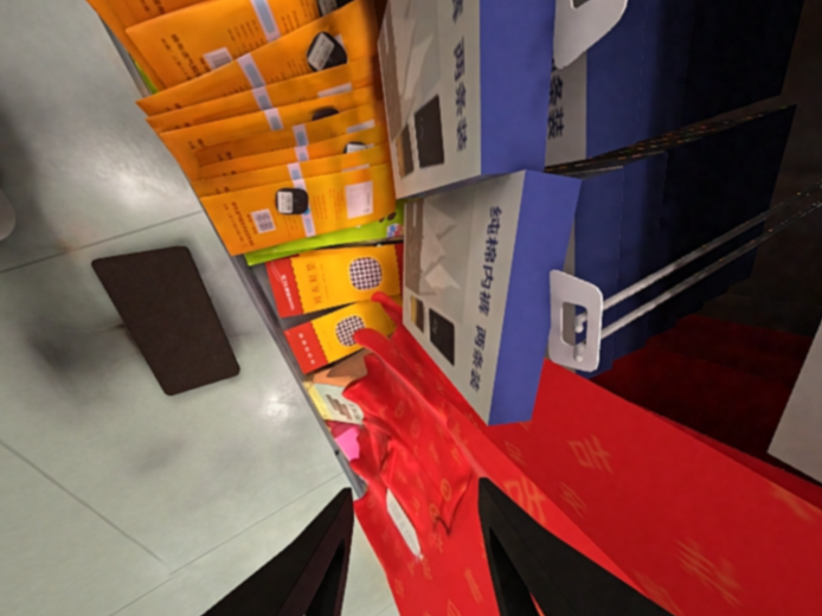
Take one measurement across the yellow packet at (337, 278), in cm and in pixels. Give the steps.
True size ≈ 9.6 cm
Opposite edges: (334, 254), (342, 304)
Size in the image = √((342 - 334)² + (304 - 254)²) = 51 px
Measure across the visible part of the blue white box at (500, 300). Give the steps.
True size ≈ 13.8 cm
Opposite edges: (479, 182), (522, 421)
Size in the image = √((522 - 479)² + (421 - 182)²) = 243 px
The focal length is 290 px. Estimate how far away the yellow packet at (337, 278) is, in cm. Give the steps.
Distance = focal length × true size / size in the image = 290 × 9.6 / 51 = 54.6 cm
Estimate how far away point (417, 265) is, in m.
0.278
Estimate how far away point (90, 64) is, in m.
0.467
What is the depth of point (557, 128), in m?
0.151
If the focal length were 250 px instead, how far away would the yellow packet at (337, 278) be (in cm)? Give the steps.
Distance = focal length × true size / size in the image = 250 × 9.6 / 51 = 47.1 cm
